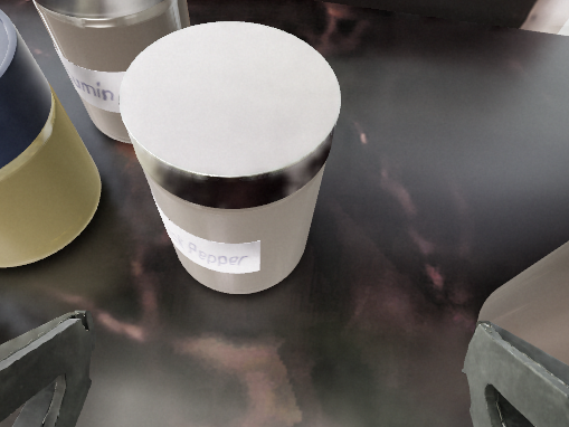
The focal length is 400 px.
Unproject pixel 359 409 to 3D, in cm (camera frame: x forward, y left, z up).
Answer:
(19.4, -3.7, -9.6)

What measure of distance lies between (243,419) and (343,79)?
0.250m

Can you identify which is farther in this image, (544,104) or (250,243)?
(544,104)

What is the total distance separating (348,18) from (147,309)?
300mm

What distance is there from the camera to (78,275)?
22.0 centimetres

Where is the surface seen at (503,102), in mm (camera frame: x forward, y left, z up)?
(314, -173, 88)

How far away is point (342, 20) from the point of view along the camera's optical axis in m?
0.356

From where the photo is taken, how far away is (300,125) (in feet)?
0.442

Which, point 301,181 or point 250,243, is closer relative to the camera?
point 301,181

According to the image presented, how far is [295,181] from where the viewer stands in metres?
0.138

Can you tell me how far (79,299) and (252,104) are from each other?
15.0 centimetres

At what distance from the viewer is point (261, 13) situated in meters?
0.353

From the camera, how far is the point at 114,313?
211mm

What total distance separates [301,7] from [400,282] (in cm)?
26.9

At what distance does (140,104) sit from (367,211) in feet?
0.526

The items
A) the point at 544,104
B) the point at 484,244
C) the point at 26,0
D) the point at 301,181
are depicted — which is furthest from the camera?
the point at 26,0

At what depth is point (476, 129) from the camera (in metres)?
0.297

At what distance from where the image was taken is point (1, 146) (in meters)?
0.160

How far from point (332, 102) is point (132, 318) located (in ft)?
0.501

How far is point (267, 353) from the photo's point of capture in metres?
0.205

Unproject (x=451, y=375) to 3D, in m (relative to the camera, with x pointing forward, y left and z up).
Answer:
(0.205, -0.086, -0.084)

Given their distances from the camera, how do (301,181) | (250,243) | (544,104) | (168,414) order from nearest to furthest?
(301,181), (250,243), (168,414), (544,104)

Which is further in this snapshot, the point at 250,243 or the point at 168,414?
the point at 168,414
